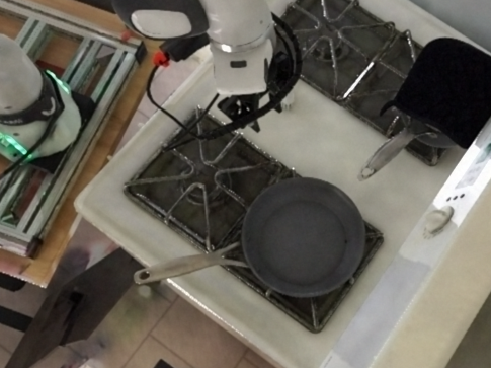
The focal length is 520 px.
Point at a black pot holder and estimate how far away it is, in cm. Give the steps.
Location: (451, 72)
Edges: (411, 68), (487, 121)
Apparent size = sqrt((487 - 411)**2 + (121 - 68)**2) = 93 px
Physical size ~ 16.3 cm
Depth = focal length * physical size / apparent size = 520 * 16.3 / 93 = 91.1 cm
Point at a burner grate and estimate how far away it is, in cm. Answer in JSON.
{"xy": [200, 142], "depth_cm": 95.9}
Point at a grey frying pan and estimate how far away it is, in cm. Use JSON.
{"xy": [306, 223], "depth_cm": 92.3}
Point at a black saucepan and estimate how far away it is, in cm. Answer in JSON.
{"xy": [436, 137], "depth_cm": 93.4}
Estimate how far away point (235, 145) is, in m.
1.02
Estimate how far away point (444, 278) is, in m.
0.67
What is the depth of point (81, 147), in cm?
104.9
